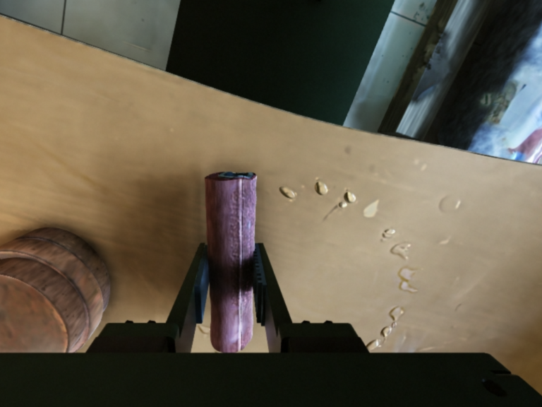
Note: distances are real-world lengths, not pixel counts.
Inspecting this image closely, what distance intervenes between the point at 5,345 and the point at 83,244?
0.07m

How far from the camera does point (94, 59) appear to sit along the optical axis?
137 millimetres

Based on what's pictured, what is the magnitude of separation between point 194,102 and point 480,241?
23.2 cm

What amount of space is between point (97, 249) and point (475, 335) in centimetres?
32.0

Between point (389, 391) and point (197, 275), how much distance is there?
0.09 m

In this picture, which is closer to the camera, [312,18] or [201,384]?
[201,384]

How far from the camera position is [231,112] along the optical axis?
0.519 feet

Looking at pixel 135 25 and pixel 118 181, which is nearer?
pixel 118 181

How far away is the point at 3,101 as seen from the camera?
13.3cm

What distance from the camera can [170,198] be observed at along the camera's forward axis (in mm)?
167

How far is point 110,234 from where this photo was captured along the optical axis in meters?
0.17

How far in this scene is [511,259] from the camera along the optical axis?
8.70 inches

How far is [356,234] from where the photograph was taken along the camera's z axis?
0.644 ft

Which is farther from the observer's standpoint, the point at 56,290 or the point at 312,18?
the point at 312,18

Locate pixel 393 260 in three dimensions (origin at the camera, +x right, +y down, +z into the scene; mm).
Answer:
(91, 44, 207)

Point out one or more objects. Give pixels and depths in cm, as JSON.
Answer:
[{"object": "purple cylinder", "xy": [225, 189], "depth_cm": 12.7}, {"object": "wooden disc", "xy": [37, 309], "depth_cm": 12.2}]

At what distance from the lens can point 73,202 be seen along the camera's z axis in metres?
0.16

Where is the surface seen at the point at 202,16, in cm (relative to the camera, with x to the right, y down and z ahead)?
(-17.9, -47.4, 60.5)
